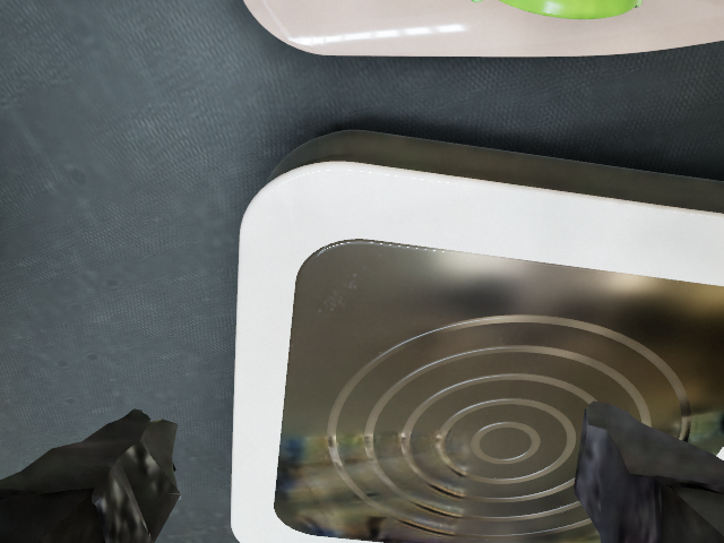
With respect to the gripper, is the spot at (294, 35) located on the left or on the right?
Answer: Horizontally, the spot at (294, 35) is offset from the gripper to the left.
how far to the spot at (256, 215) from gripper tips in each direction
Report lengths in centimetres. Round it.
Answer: Along the gripper's own axes, the spot at (256, 215) is offset from the fingertips by 2 centimeters to the left, 3 centimeters up and 4 centimeters forward.
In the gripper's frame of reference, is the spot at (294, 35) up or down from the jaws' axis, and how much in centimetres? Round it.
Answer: In the gripper frame, the vertical correction needed to align with the spot at (294, 35) is 6 centimeters up.
